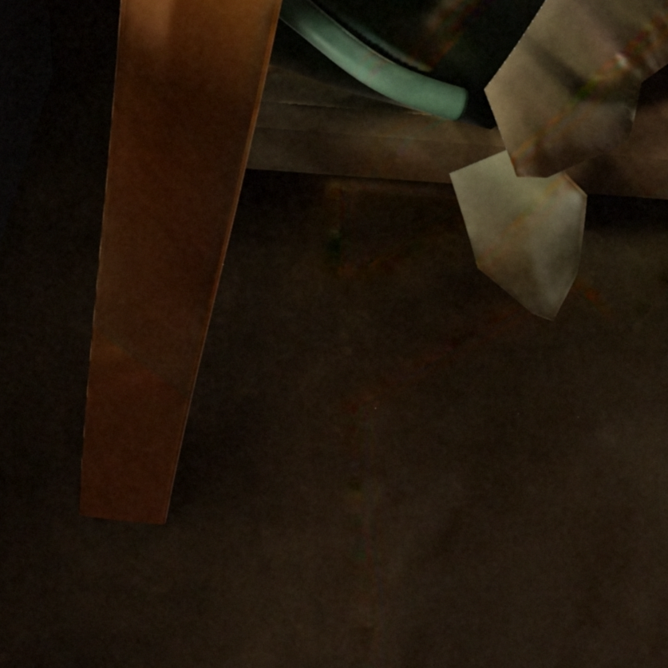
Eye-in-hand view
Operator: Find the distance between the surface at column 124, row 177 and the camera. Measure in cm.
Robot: I'd estimate 43.0 centimeters.
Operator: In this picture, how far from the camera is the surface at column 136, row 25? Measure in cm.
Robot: Looks like 37.1 centimeters.
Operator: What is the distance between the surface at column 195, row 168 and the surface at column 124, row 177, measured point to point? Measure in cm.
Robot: ~2.9 centimeters
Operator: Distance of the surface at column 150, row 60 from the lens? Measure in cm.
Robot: Depth: 38.3 centimeters.
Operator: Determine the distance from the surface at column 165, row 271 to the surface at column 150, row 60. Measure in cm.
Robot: approx 11.5 centimeters
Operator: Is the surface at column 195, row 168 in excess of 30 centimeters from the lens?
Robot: yes
